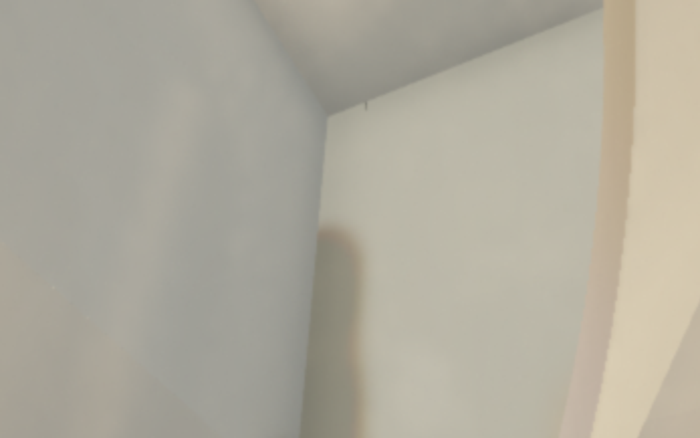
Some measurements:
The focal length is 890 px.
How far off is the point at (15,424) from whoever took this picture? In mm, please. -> The camera is 90 millimetres from the point at (15,424).
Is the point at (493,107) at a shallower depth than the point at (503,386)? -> no
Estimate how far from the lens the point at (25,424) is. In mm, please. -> I'd estimate 91 millimetres.
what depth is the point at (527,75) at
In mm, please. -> It's roughly 180 millimetres from the lens.
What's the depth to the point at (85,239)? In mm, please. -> It's 109 millimetres away.
